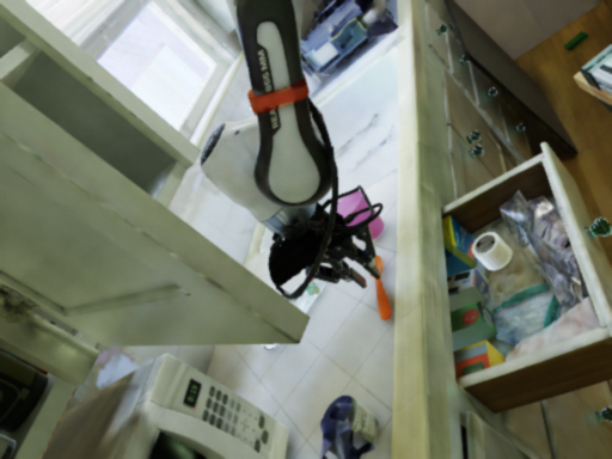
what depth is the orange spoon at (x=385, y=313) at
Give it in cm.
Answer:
82.7
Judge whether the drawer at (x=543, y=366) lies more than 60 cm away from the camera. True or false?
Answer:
True
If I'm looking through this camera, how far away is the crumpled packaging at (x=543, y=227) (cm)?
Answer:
96.9
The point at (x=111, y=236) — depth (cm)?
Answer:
31.5
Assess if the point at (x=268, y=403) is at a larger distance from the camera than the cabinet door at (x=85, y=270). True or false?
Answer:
True
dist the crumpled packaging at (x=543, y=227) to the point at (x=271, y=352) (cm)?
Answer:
56.6
